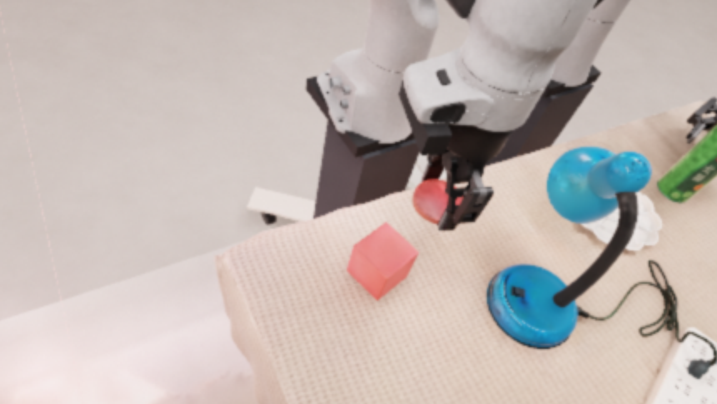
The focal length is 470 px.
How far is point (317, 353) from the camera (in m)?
0.665
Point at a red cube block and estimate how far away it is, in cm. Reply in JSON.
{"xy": [372, 267], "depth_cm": 67.3}
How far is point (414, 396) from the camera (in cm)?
65.2
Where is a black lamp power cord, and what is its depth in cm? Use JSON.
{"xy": [676, 321], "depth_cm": 77.4}
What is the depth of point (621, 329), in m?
0.759
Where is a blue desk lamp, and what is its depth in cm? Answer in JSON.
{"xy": [544, 299], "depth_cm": 73.4}
